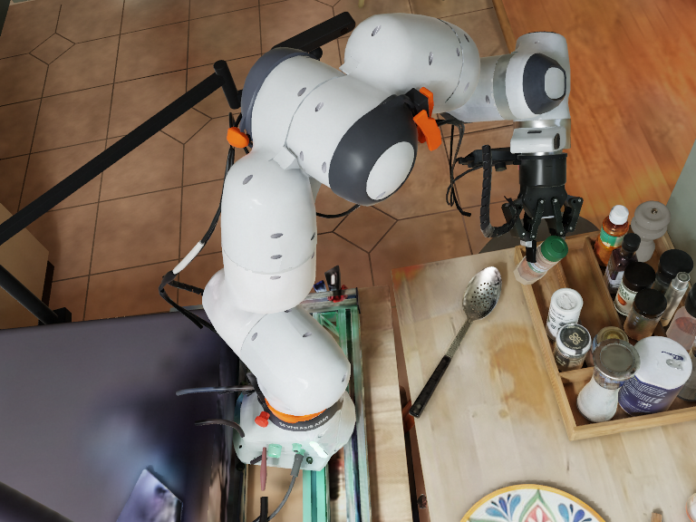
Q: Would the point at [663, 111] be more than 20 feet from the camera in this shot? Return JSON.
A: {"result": false}
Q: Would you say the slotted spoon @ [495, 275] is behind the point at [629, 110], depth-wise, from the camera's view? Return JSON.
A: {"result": false}
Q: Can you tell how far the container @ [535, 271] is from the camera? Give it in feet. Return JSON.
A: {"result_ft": 3.7}
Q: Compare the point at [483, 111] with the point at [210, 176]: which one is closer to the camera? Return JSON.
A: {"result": "point at [483, 111]"}
